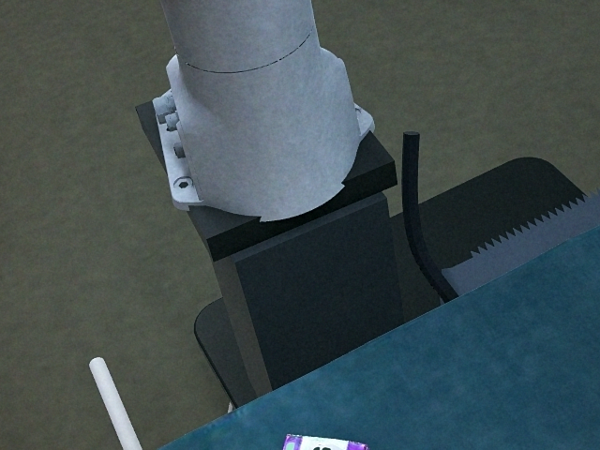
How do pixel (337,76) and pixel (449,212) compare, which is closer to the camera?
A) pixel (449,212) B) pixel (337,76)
B
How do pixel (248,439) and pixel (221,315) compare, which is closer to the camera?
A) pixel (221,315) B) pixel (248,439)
B
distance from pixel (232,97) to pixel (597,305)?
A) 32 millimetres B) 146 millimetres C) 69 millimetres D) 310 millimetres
D
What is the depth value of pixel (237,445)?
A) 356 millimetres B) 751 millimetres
B
